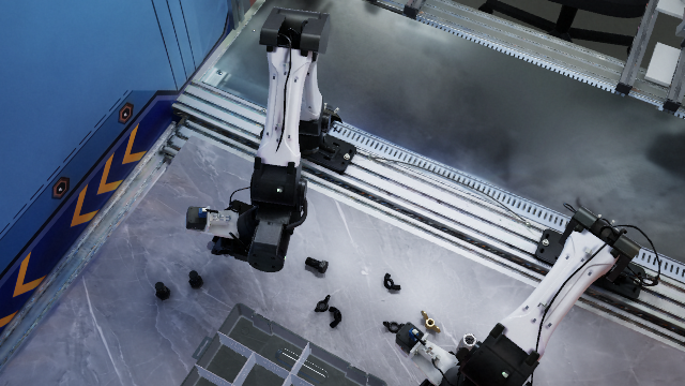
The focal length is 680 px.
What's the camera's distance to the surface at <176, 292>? 125 cm
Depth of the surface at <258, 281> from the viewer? 127 cm
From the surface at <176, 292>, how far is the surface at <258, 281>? 15 cm
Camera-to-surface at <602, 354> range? 121 cm
